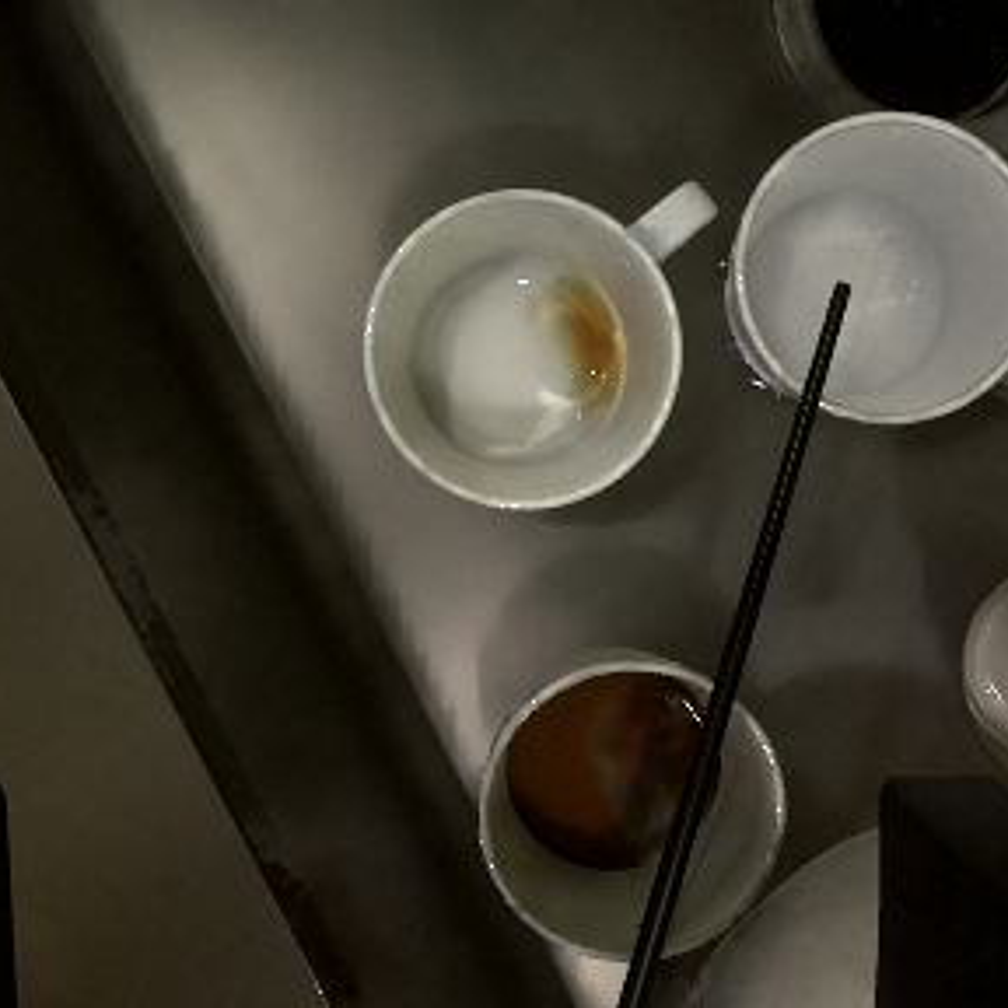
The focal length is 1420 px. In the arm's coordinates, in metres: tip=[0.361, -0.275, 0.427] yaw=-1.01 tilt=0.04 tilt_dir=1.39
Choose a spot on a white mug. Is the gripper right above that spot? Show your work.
White mug: at (978, 285)
Spot straight below the gripper: (534, 486)
Gap right in the image: about 0.126 m
Gap up in the image: about 0.060 m
Image right, in the arm's axes = (cos(yaw), sin(yaw)) = (cos(-1.01), sin(-1.01)) = (0.532, -0.847)
Image up, in the arm's axes = (-sin(yaw), cos(yaw)) = (0.847, 0.532)
Move = gap right * image right + gap up * image up = 0.126 * (0.532, -0.847) + 0.060 * (0.847, 0.532) = (0.118, -0.075) m
New position = tip + move = (0.361, -0.275) + (0.118, -0.075) = (0.479, -0.350) m
Length of the move = sqrt(0.118^2 + (-0.075)^2) = 0.140 m
Lined up (within 0.02 m)? 0.140 >= 0.02, so no
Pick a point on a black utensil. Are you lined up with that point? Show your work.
Black utensil: at (719, 694)
Spot straight below the gripper: (534, 486)
Gap right in the image: about 0.053 m
Gap up in the image: about -0.056 m
Image right, in the arm's axes = (cos(yaw), sin(yaw)) = (cos(-1.01), sin(-1.01)) = (0.532, -0.847)
Image up, in the arm's axes = (-sin(yaw), cos(yaw)) = (0.847, 0.532)
Move = gap right * image right + gap up * image up = 0.053 * (0.532, -0.847) + (-0.056) * (0.847, 0.532) = (-0.019, -0.075) m
New position = tip + move = (0.361, -0.275) + (-0.019, -0.075) = (0.342, -0.350) m
Length of the move = sqrt((-0.019)^2 + (-0.075)^2) = 0.077 m
Lined up (within 0.02 m)? 0.077 >= 0.02, so no
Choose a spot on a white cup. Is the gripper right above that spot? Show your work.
White cup: at (512, 351)
Spot straight below the gripper: (534, 486)
Gap right in the image: about -0.009 m
Gap up in the image: about 0.041 m
Image right, in the arm's axes = (cos(yaw), sin(yaw)) = (cos(-1.01), sin(-1.01)) = (0.532, -0.847)
Image up, in the arm's axes = (-sin(yaw), cos(yaw)) = (0.847, 0.532)
Move = gap right * image right + gap up * image up = -0.009 * (0.532, -0.847) + 0.041 * (0.847, 0.532) = (0.030, 0.029) m
New position = tip + move = (0.361, -0.275) + (0.030, 0.029) = (0.391, -0.246) m
Length of the move = sqrt(0.030^2 + 0.029^2) = 0.042 m
Lined up (within 0.02 m)? 0.042 >= 0.02, so no
